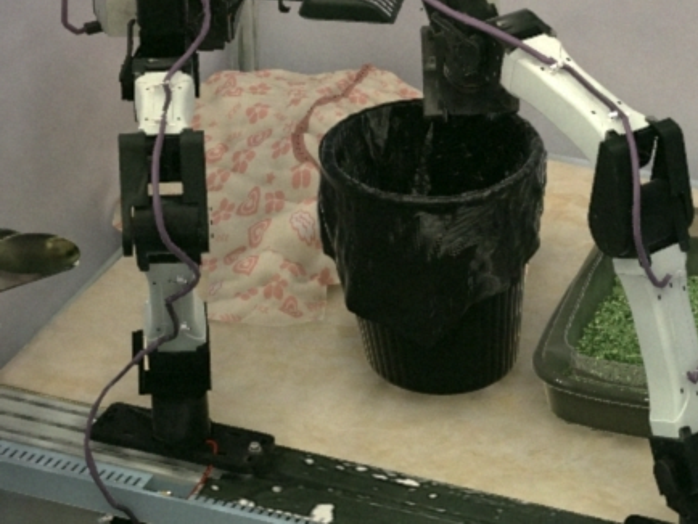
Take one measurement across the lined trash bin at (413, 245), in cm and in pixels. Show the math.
True span ≈ 23.8 cm
Edge pixels: (318, 235), (532, 258)
Span in pixels = √((532 − 318)² + (258 − 235)²) = 215 px
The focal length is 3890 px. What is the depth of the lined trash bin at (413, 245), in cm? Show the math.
Depth = focal length × true span ÷ span in pixels = 3890 × 23.8 ÷ 215 = 430.6 cm
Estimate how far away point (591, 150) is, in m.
3.95
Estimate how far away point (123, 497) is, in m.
4.21
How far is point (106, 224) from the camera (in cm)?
471.1
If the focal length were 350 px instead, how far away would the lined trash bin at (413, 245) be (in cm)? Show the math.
Depth = focal length × true span ÷ span in pixels = 350 × 23.8 ÷ 215 = 38.7 cm
